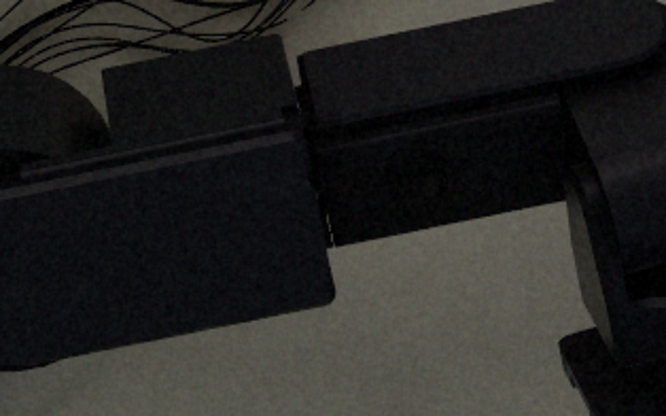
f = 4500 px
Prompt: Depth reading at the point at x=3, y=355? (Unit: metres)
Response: 1.81 metres, roughly.

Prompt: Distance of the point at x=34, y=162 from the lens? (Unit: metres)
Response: About 1.79 metres.

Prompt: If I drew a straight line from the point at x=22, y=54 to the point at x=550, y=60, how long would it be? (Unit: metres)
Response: I get 0.32 metres.

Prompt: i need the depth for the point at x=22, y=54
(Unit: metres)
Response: Estimated at 2.05 metres.

